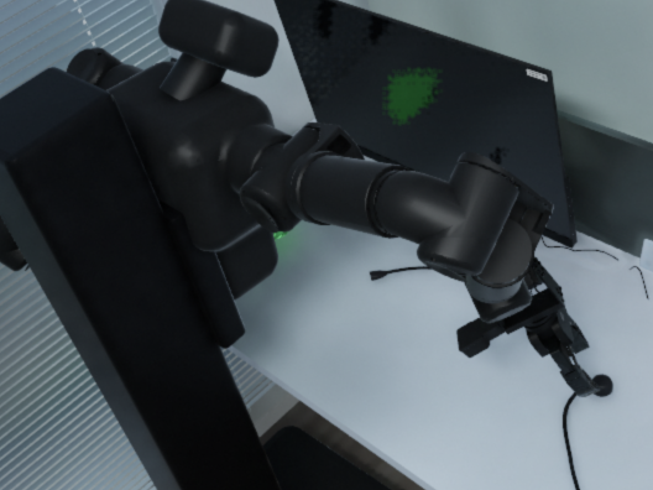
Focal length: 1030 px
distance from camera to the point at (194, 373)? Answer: 5.2 feet
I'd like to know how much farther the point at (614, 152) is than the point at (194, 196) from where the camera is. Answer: 1.0 feet
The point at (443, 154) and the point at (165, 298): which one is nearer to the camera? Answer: the point at (165, 298)
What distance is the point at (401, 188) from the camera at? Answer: 3.7 feet
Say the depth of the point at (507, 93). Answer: 5.2 feet
